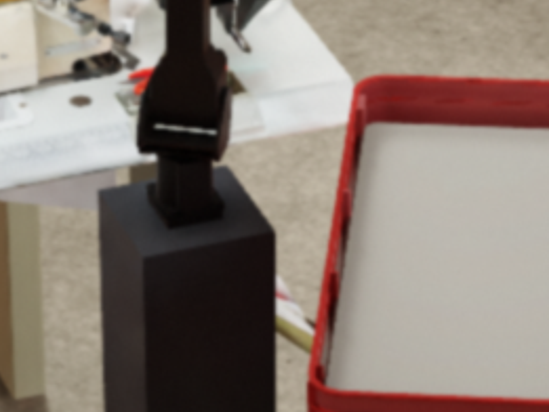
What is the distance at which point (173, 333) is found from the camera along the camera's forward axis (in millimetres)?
4233

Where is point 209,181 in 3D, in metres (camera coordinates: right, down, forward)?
(-0.065, -0.024, 4.207)

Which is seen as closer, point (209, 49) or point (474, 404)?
point (474, 404)

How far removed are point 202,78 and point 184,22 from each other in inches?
2.43

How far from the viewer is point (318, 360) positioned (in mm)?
3945

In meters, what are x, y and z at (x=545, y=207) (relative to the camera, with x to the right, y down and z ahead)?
(0.269, 0.001, 4.179)

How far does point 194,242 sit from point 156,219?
59 millimetres

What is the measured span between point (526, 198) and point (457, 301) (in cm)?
19.9

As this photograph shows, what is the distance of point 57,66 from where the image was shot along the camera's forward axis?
4477mm

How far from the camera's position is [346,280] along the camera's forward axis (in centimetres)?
407.1

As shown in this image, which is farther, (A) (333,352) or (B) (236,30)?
(B) (236,30)

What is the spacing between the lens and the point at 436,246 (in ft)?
13.516

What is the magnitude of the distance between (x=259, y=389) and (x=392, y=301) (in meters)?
0.312

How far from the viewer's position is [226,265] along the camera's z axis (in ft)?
13.832

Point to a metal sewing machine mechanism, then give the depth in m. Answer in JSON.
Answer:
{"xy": [89, 22], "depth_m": 4.345}

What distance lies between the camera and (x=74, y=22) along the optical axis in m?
4.346

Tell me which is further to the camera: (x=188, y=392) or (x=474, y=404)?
(x=188, y=392)

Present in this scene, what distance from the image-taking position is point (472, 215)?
416.7 centimetres
